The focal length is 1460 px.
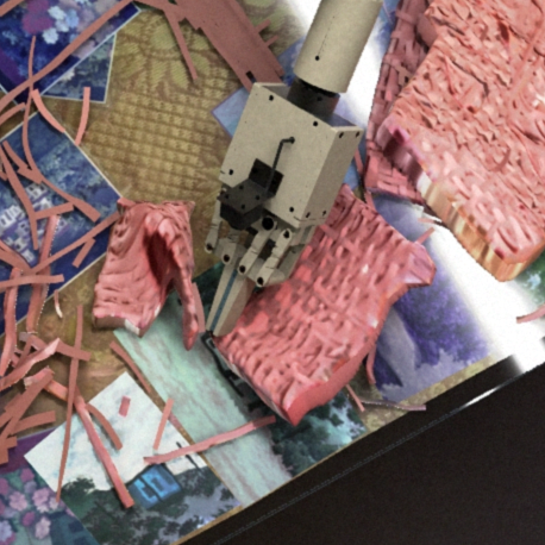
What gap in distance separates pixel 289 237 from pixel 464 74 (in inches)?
8.63

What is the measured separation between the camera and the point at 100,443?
3.870 ft

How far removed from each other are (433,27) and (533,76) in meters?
0.09

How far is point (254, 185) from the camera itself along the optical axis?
1.09 m

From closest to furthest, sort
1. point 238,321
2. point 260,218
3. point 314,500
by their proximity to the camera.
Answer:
1. point 260,218
2. point 238,321
3. point 314,500

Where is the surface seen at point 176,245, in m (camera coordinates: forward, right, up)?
(1.144, -0.075, 0.021)

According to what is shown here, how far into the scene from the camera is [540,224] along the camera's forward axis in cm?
118.3

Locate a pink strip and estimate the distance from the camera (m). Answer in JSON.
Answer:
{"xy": [33, 315], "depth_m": 1.191}

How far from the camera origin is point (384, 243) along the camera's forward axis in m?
1.14

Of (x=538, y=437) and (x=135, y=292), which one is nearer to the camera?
(x=135, y=292)

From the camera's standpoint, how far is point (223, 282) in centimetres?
113.6

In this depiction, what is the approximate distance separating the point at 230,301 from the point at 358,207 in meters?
0.13

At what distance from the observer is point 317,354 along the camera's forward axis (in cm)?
113.8

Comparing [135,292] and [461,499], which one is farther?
[461,499]

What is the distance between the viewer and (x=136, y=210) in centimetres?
115.7

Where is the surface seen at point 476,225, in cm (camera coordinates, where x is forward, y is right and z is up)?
(118.0, 16.5, 3.8)

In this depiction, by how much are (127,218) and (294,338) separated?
0.536 ft

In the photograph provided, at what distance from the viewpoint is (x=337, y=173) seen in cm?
108.8
